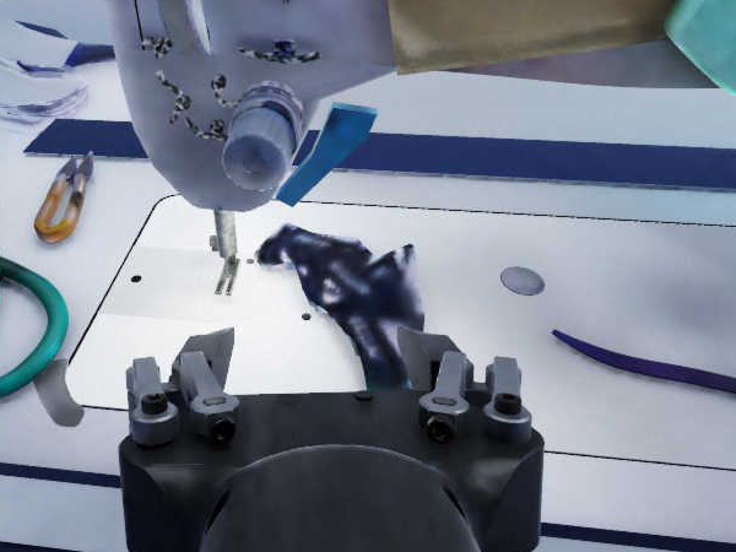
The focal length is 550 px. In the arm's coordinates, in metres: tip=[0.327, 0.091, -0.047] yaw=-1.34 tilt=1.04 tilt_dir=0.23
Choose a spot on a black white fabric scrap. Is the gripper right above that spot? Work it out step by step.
Black white fabric scrap: at (369, 324)
Where the gripper would land: (314, 379)
Gap right in the picture ≈ 0.028 m
Gap up in the picture ≈ 0.024 m
Picture right, in the arm's axes = (cos(yaw), sin(yaw)) = (cos(-1.34), sin(-1.34)) = (0.229, -0.973)
Picture up, in the arm's axes = (-sin(yaw), cos(yaw)) = (0.973, 0.229)
Move = gap right × picture right + gap up × picture up = 0.028 × (0.229, -0.973) + 0.024 × (0.973, 0.229) = (0.030, -0.022) m
Target = tip + move = (0.327, 0.091) + (0.030, -0.022) = (0.357, 0.069) m
Length of the move = √(0.030² + (-0.022)²) = 0.037 m
Lined up (within 0.02 m)? 0.037 ≥ 0.02, so no
